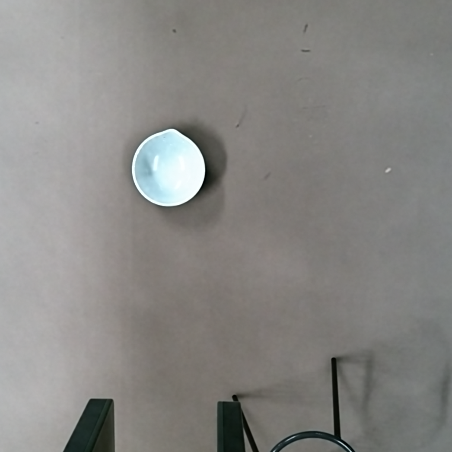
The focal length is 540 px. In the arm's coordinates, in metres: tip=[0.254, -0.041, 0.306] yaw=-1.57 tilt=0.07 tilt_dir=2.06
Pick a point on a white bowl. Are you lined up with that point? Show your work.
White bowl: pixel (155, 170)
Going straight down, the gripper lands at: (222, 233)
Offset right in the picture ≈ -0.064 m
Offset up in the picture ≈ 0.059 m
Picture right, in the arm's axes = (cos(yaw), sin(yaw)) = (cos(-1.57), sin(-1.57)) = (0.001, -1.000)
Picture up, in the arm's axes = (-sin(yaw), cos(yaw)) = (1.000, 0.001)
Move = offset right × picture right + offset up × picture up = -0.064 × (0.001, -1.000) + 0.059 × (1.000, 0.001) = (0.059, 0.064) m
Target = tip + move = (0.254, -0.041) + (0.059, 0.064) = (0.313, 0.023) m
Distance to move = √(0.059² + 0.064²) = 0.087 m
Lined up (within 0.02 m)? 0.087 ≥ 0.02, so no
